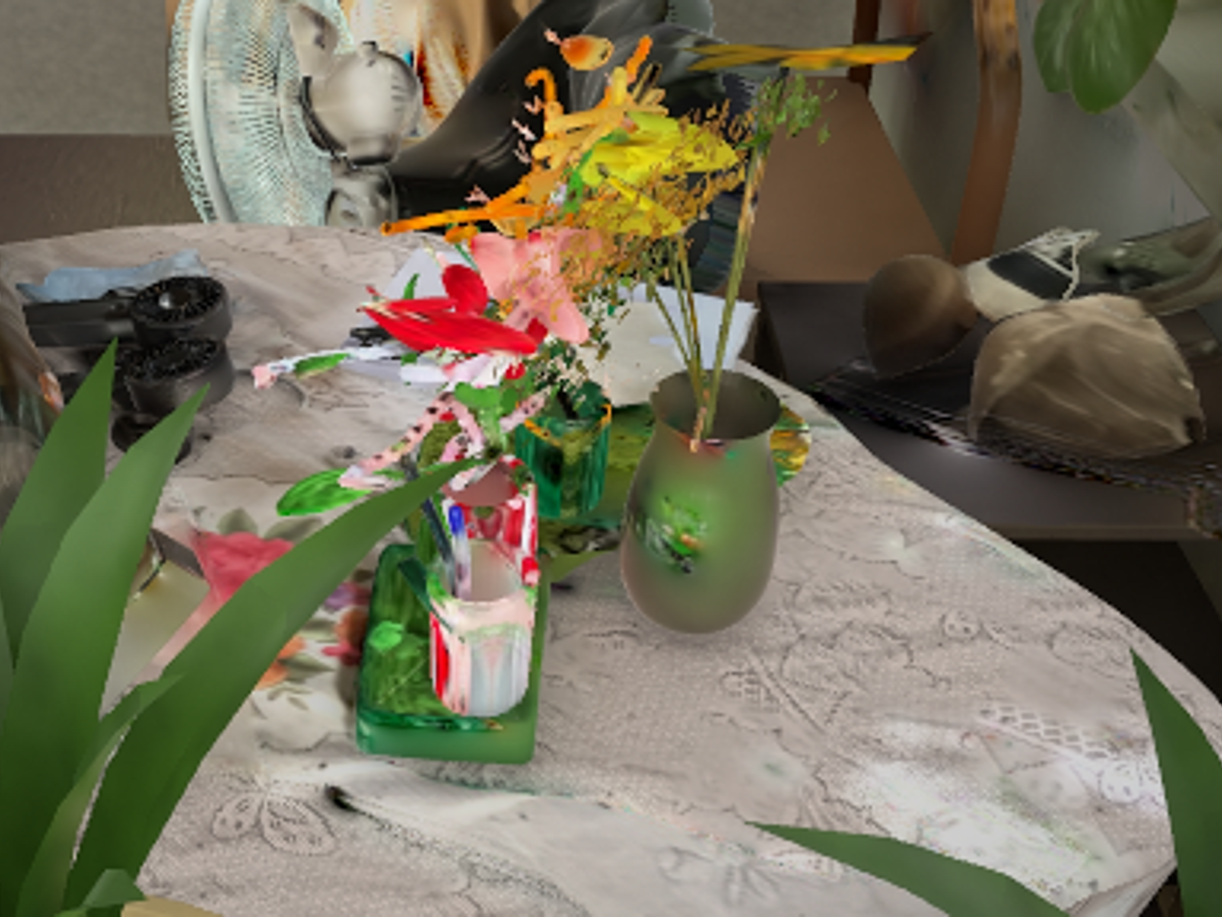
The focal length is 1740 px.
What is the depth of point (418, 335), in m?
0.944
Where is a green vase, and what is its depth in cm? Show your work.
Location: (704, 495)
Edges: (627, 501), (779, 504)
Apparent size = √((779 − 627)² + (504 − 501)²) = 152 px
Actual size ≈ 9.4 cm
Depth = focal length × actual size ÷ apparent size = 1740 × 9.4 ÷ 152 = 107.6 cm
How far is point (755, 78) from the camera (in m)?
1.673
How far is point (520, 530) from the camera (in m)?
1.060
